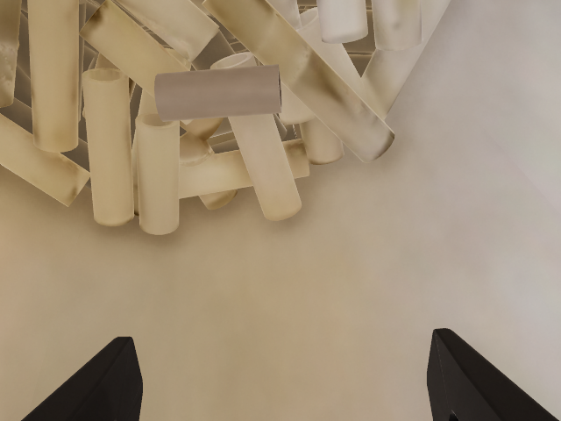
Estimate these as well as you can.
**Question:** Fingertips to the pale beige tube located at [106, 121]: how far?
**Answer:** 0.142 metres

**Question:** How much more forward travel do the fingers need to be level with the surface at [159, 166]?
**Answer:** 0.125 metres

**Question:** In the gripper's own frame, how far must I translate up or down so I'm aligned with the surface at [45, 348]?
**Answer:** down 0.062 metres

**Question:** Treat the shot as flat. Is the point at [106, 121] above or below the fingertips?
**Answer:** above

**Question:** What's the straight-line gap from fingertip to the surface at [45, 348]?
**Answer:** 0.121 metres

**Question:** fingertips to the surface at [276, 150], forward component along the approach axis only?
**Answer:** 0.127 metres

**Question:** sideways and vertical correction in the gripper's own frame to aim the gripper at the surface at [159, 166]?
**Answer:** left 0.049 metres / down 0.023 metres

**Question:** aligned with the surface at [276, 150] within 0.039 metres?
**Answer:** yes

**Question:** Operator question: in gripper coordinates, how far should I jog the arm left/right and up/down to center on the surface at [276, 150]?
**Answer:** left 0.002 metres / down 0.017 metres

